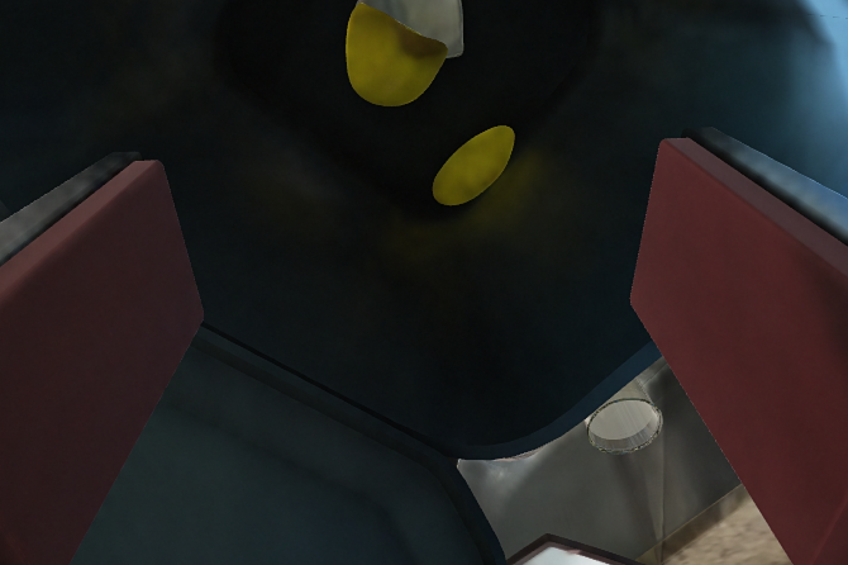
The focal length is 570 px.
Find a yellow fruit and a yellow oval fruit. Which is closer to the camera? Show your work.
Yellow fruit: at (406, 67), depth ≈ 24.7 cm
Yellow oval fruit: at (468, 162), depth ≈ 29.4 cm
Compare the depths: 24.7 < 29.4
Answer: yellow fruit
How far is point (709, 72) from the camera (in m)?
0.175
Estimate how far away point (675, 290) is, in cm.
6.5
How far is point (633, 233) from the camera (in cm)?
17.4
